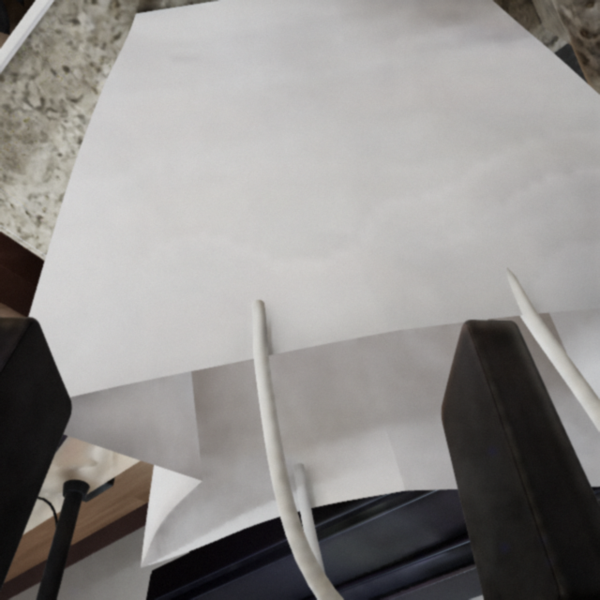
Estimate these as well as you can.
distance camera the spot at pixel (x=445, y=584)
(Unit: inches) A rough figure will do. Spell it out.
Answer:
forty-nine inches
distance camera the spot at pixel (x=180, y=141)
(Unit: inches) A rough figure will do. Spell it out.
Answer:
nine inches
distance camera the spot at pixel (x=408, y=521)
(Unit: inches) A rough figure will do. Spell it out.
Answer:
forty-six inches
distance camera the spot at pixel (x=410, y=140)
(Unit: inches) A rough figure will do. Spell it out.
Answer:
eight inches
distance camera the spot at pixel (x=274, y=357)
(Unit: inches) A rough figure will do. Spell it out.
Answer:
twelve inches
